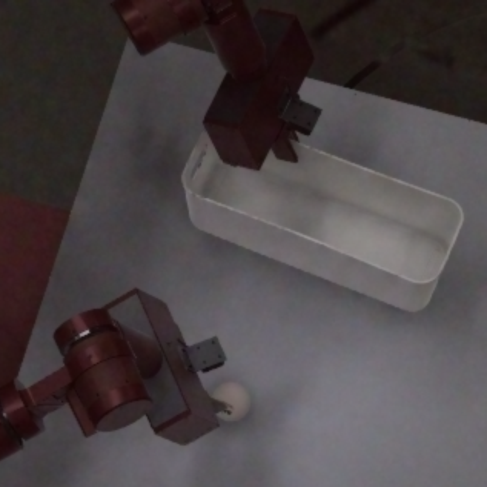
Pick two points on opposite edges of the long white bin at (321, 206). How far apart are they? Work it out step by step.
Real span ≈ 12.2 cm
Opposite edges: (295, 267), (338, 158)
Span in pixels = sqrt((338 - 295)^2 + (267 - 158)^2) = 117 px
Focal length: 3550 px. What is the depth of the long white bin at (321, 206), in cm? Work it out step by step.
Distance = focal length * real span / span in pixels = 3550 * 12.2 / 117 = 370.2 cm
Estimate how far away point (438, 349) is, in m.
3.65
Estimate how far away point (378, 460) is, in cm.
361.0
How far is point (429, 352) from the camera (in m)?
3.65
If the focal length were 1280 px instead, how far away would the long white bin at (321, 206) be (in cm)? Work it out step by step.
Distance = focal length * real span / span in pixels = 1280 * 12.2 / 117 = 133.5 cm
